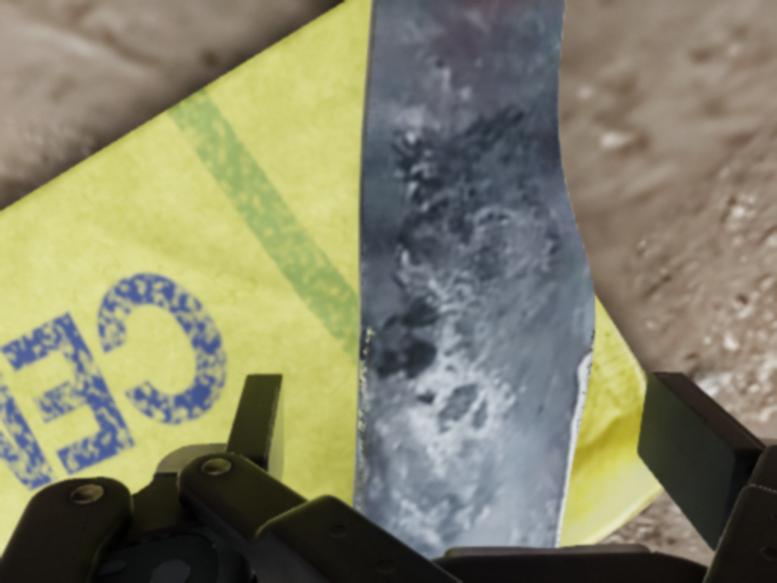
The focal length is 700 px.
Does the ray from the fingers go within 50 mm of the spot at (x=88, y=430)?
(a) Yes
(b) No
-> (b) No
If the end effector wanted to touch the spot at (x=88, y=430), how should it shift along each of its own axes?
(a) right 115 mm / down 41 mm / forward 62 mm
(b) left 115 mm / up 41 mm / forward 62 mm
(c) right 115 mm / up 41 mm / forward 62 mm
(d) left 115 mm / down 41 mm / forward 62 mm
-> (d) left 115 mm / down 41 mm / forward 62 mm
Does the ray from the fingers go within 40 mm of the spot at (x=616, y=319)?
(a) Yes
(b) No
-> (b) No
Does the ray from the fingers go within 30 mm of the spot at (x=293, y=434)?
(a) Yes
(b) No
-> (b) No
